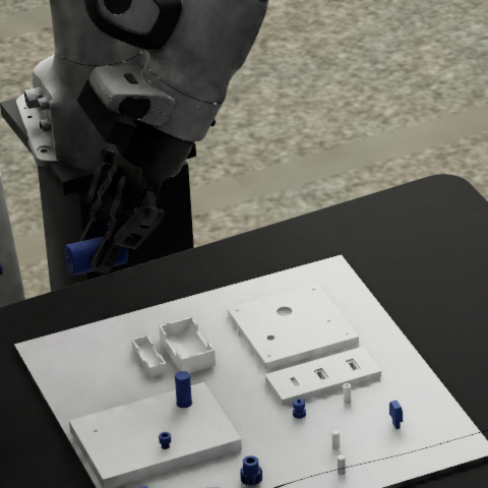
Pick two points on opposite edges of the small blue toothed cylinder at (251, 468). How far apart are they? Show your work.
Actual size: about 2.9 cm
Endpoints: (251, 455), (251, 484)
Size in pixels = 484 - 455 = 29 px
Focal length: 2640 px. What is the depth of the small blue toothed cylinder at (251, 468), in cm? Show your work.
Distance from the camera = focal length * actual size / size in pixels = 2640 * 2.9 / 29 = 264.0 cm
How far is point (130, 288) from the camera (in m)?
2.921
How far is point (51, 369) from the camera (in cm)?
279.6
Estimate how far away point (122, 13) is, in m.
2.642
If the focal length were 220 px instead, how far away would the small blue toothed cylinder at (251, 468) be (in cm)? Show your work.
Distance from the camera = focal length * actual size / size in pixels = 220 * 2.9 / 29 = 22.0 cm
